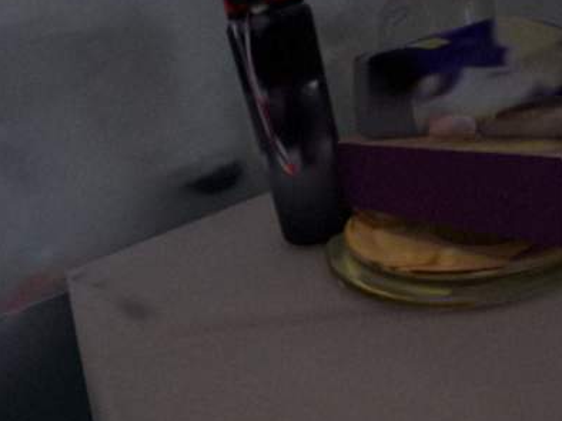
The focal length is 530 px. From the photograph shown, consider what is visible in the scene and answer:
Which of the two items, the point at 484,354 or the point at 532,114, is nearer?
the point at 484,354

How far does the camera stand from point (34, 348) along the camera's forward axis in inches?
26.33

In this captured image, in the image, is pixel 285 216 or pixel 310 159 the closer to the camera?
pixel 310 159

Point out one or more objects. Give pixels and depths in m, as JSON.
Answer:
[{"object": "purple box", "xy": [421, 189], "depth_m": 0.448}, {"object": "black water bottle", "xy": [307, 119], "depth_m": 0.503}, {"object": "small translucent bag", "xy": [559, 123], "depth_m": 0.385}]

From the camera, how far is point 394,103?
46.7 cm

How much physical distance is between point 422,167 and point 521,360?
0.175m

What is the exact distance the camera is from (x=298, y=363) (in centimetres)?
37.8

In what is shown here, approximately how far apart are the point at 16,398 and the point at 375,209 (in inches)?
20.10

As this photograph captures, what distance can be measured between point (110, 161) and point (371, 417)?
0.492 m

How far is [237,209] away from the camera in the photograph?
724 mm

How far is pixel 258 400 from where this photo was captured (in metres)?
0.352

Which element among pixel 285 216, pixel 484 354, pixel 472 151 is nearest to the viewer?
pixel 484 354

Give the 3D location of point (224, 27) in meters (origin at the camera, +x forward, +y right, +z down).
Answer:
(0.704, -0.073, -0.236)

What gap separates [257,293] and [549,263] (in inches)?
9.71

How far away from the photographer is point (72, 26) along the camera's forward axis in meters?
0.631

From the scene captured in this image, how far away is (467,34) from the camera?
0.461 meters

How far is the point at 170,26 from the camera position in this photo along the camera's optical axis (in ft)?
2.218

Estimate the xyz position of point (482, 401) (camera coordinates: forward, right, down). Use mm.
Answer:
(302, 117, 110)
